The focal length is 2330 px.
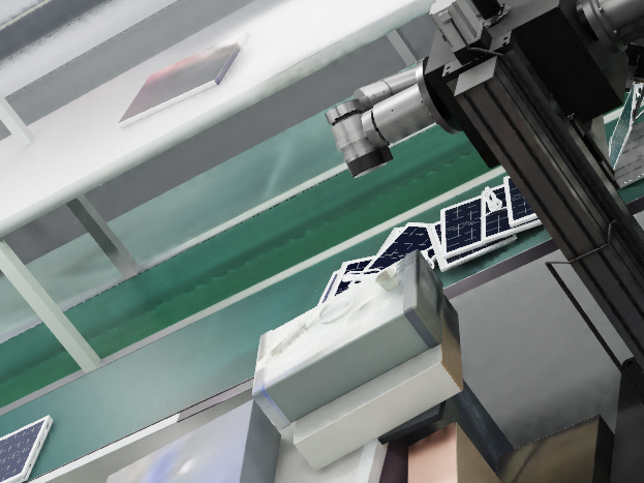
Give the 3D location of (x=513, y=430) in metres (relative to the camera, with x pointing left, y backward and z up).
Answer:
(-0.460, -5.596, -0.455)

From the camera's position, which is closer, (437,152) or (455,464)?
(455,464)

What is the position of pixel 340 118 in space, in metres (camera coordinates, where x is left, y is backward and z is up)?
(-0.036, -4.463, 0.235)

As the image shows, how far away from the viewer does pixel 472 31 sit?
409.5cm

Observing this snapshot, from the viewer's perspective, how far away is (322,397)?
442.0 cm

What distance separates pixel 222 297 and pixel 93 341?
1.403 feet

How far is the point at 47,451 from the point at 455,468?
1286 mm

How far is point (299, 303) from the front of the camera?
5.071 meters

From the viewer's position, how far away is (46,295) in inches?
212.82

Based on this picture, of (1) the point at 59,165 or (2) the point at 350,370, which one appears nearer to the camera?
(2) the point at 350,370

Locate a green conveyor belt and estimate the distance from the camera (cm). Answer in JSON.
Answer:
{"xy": [344, 200], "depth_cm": 538.4}

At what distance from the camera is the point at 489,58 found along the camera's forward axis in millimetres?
4104

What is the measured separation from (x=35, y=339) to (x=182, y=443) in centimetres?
132.8

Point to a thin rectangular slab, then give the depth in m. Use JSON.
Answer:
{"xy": [178, 80], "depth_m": 5.291}

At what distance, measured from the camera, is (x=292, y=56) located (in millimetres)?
5000

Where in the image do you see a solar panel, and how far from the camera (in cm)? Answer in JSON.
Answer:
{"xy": [631, 151], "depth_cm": 469.4}

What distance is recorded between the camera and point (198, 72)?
17.198 feet

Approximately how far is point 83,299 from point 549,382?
46.90 inches

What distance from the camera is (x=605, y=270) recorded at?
420.5cm

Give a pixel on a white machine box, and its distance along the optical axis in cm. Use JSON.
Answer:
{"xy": [312, 352], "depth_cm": 442.2}

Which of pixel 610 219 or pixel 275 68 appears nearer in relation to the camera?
pixel 610 219
